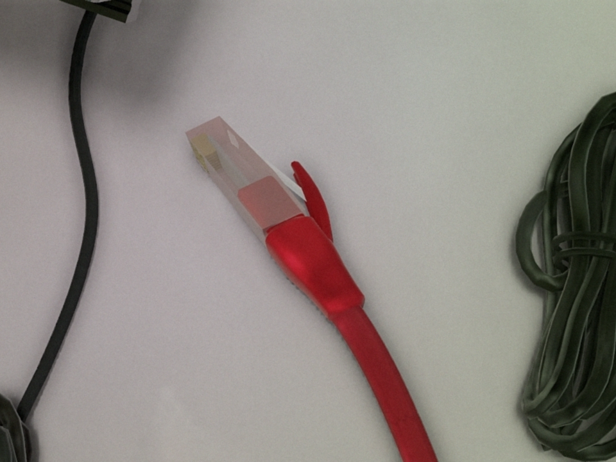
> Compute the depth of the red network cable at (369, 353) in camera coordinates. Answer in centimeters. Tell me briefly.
Around 22.2 cm.
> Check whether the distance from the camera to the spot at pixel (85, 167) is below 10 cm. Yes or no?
no
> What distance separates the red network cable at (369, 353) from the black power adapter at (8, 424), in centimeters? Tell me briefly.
About 6.4 cm, straight-line.
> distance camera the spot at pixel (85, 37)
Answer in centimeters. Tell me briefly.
Maybe 24.2 cm.
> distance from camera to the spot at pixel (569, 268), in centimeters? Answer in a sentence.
I'd say 22.2 cm.
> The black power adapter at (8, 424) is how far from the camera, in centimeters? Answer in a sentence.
That's 21.3 cm.
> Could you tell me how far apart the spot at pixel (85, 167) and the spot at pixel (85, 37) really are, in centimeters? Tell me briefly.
Estimated: 2.6 cm.
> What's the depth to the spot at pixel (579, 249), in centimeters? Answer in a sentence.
I'd say 22.0 cm.
